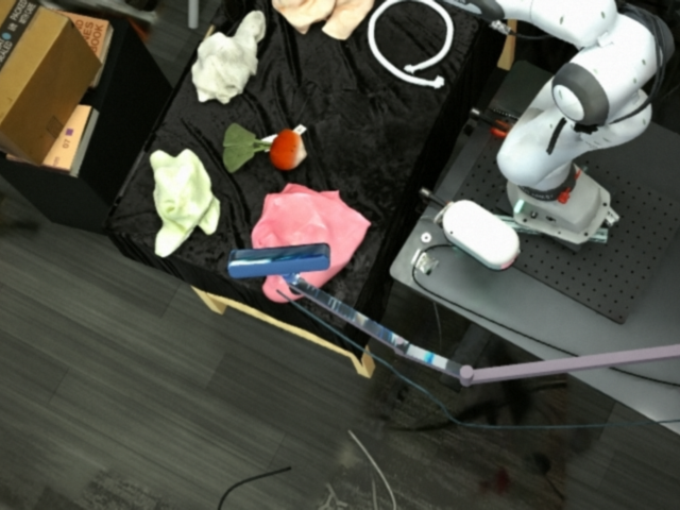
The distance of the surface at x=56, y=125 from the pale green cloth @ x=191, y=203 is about 2.3 feet.
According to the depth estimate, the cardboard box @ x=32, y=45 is 9.2 feet from the camera.
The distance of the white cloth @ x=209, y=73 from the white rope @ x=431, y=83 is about 1.7 feet.
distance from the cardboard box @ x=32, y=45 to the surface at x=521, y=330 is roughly 4.6 feet
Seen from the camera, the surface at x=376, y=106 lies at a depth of 8.4 feet.
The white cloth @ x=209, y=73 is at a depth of 8.4 feet.
